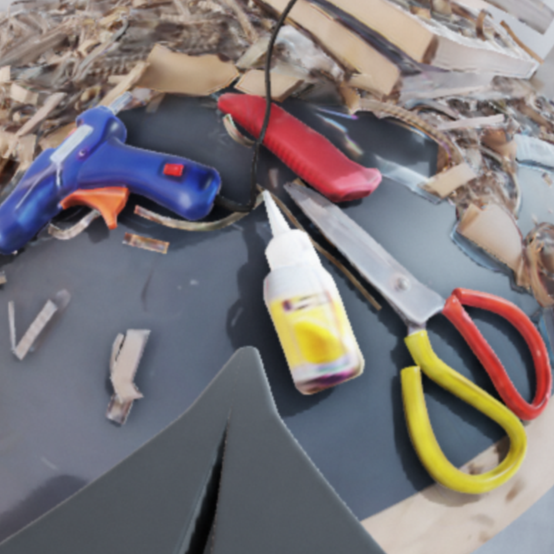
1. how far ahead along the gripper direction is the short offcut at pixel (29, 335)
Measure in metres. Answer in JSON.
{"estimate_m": 0.040}
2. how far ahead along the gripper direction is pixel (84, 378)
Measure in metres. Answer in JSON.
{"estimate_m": 0.033}
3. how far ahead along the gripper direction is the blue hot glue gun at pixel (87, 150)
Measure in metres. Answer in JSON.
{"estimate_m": 0.108}
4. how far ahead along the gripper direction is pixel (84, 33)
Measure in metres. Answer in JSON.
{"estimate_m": 0.248}
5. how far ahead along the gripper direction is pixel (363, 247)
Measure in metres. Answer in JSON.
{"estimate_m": 0.110}
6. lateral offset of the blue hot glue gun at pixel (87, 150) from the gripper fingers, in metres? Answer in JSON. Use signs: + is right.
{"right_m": -0.098}
